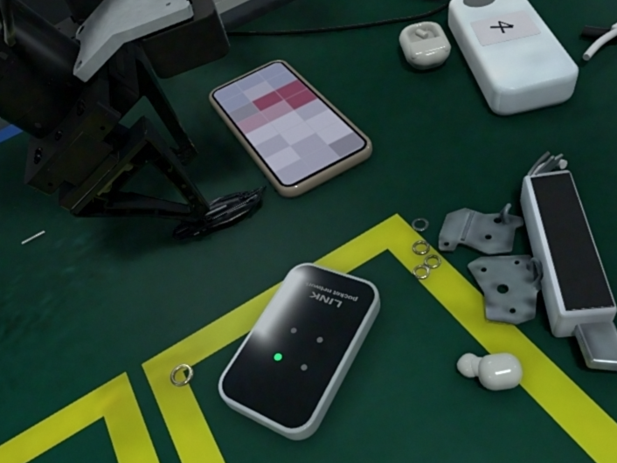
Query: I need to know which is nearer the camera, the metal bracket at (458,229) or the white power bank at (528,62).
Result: That would be the metal bracket.
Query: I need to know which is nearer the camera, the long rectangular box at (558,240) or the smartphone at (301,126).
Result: That would be the long rectangular box.
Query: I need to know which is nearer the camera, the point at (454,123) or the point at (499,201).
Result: That would be the point at (499,201).
